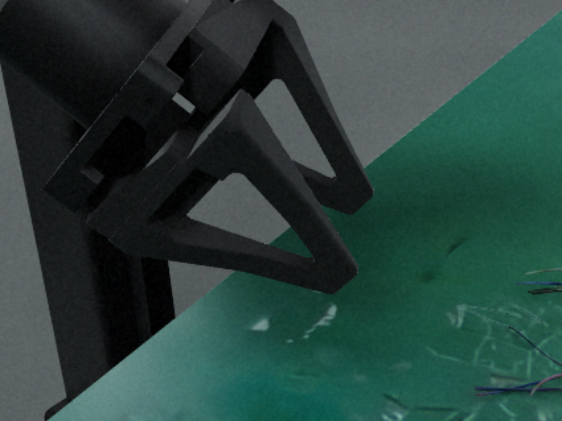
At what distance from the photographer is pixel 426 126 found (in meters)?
0.85

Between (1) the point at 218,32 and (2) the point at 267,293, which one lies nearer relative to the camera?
(1) the point at 218,32

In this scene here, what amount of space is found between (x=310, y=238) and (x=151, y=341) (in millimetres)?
279

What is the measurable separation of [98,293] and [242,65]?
0.74 metres

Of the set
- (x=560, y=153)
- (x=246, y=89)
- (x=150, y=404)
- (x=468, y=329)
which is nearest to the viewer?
(x=246, y=89)

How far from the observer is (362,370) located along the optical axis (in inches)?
21.50

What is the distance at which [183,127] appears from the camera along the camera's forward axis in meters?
0.31

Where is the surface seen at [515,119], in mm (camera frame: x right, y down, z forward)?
(201, -78, 851)

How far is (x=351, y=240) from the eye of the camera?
0.68 m

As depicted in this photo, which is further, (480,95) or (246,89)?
(480,95)

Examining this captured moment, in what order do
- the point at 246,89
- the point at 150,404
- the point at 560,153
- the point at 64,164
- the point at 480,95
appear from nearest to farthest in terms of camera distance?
the point at 64,164, the point at 246,89, the point at 150,404, the point at 560,153, the point at 480,95

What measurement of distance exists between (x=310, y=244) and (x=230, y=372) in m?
0.24

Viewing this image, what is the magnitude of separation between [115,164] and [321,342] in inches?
10.40

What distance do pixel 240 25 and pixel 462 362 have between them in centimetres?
27.9

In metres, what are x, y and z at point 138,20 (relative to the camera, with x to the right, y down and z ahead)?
(-0.046, -0.062, 0.315)

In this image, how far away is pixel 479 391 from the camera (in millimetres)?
524

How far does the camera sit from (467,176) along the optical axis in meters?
0.76

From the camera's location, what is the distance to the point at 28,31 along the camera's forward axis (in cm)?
31.1

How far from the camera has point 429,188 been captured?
2.437 ft

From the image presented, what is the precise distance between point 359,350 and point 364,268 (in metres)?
0.09

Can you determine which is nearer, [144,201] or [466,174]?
[144,201]

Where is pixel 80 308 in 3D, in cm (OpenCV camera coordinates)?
(-21.8, 10.6, 105.4)

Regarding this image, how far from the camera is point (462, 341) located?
1.855 feet
